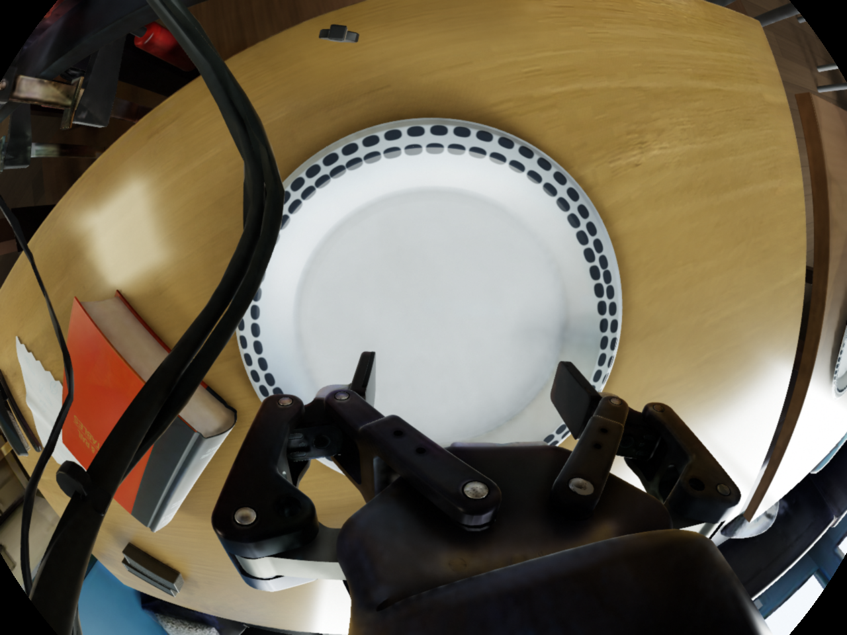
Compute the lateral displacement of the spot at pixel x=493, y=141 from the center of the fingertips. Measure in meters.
Measured left/right from the fingertips, the spot at pixel x=493, y=141 sits 0.018 meters right.
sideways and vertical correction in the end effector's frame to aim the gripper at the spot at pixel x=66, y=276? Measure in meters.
To center the spot at pixel x=66, y=276 on the tool axis, the gripper moves 0.384 meters left and 0.053 meters up.
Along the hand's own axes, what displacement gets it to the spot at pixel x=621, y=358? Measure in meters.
Measured from the fingertips in the gripper's frame, the spot at pixel x=621, y=358 lies 0.134 meters right, 0.027 meters down and 0.054 meters forward.
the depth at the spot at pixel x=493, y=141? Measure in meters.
The z-distance from the camera to the spot at pixel x=493, y=141 is 0.165 meters.
